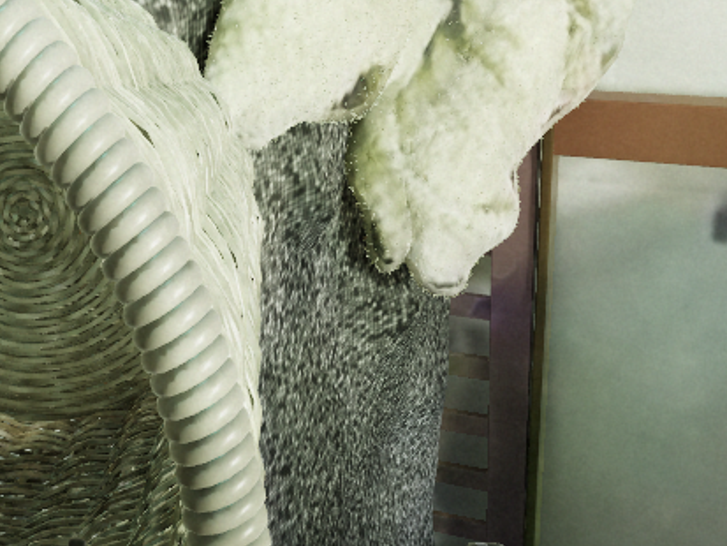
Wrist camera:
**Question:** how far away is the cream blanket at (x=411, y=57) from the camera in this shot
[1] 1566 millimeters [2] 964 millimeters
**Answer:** [2] 964 millimeters

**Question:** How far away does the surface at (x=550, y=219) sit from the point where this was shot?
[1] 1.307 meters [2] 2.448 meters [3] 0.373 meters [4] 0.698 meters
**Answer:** [1] 1.307 meters

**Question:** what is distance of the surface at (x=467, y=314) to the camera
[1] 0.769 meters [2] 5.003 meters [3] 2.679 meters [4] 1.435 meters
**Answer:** [4] 1.435 meters

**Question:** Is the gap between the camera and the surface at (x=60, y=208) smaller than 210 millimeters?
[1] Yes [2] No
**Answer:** [2] No

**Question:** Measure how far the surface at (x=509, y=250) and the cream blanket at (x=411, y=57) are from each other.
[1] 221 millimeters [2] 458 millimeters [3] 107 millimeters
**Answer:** [2] 458 millimeters

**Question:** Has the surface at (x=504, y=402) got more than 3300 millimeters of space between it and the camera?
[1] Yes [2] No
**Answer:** [2] No

